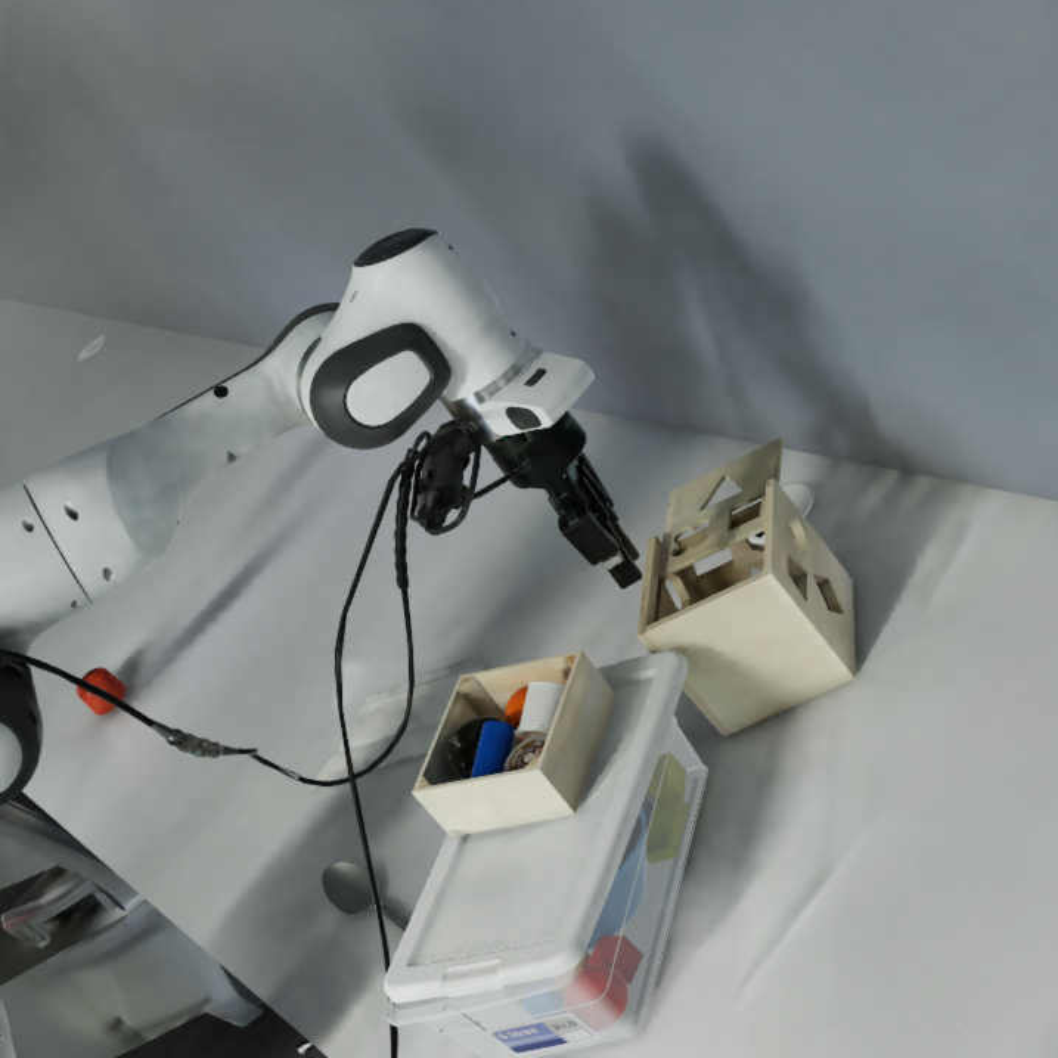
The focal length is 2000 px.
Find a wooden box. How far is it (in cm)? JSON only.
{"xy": [487, 807], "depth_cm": 168.1}
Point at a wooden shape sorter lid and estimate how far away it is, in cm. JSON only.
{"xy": [719, 530], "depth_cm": 183.5}
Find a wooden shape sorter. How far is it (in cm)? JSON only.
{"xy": [804, 633], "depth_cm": 175.4}
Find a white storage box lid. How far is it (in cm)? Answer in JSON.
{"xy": [551, 875], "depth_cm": 161.6}
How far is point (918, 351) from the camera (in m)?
1.759
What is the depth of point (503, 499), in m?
2.421
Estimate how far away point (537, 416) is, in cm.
158.8
